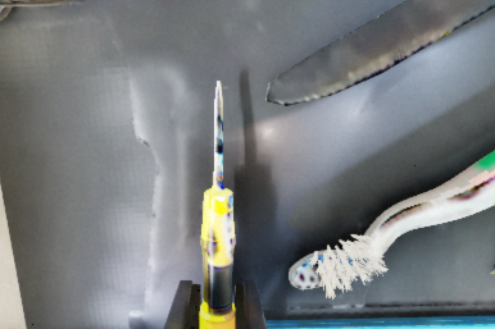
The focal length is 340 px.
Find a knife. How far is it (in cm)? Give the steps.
Position in the image: (430, 12)
Edge pixels: (391, 9), (416, 52)
Size in pixels = √((416 - 391)² + (52 - 9)²) = 50 px
Real size ≈ 1.7 cm
Distance from the camera = focal length · real size / size in pixels = 340 · 1.7 / 50 = 11.6 cm
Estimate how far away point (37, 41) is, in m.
0.115
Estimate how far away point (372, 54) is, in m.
0.114
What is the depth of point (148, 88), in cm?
11.9
